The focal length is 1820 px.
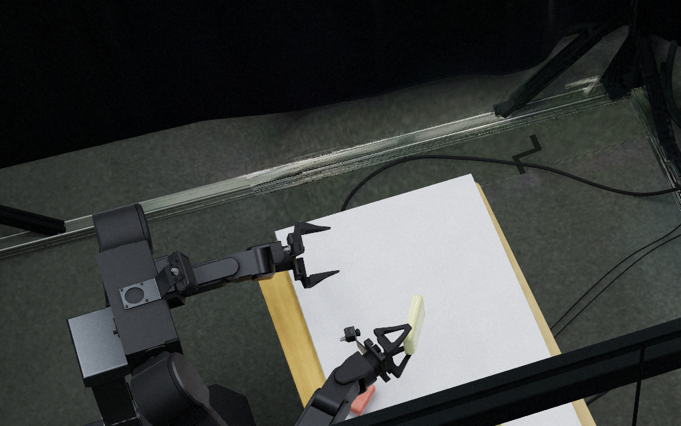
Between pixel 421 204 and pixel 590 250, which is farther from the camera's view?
pixel 590 250

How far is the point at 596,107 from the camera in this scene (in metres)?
5.38

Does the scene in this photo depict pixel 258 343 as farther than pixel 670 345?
Yes

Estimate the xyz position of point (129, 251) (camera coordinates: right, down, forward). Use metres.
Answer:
(-0.436, 0.079, 3.770)

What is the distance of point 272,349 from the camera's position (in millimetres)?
4986

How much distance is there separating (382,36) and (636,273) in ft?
3.29

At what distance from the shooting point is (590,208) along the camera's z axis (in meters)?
5.18

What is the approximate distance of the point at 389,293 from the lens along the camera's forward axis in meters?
4.29

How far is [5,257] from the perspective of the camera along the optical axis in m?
5.21

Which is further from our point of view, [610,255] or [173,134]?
[173,134]

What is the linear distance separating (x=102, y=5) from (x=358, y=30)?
744mm

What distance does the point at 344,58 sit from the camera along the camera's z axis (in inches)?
210.40

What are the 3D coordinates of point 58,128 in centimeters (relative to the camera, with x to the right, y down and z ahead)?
(-82.6, -24.7, 535.0)

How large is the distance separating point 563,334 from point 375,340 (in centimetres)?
89.9

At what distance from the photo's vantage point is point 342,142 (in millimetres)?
5385

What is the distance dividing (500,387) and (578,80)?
3.13 m

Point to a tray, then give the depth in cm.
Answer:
(419, 313), 395.0 cm

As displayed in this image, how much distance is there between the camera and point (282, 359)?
496.4cm
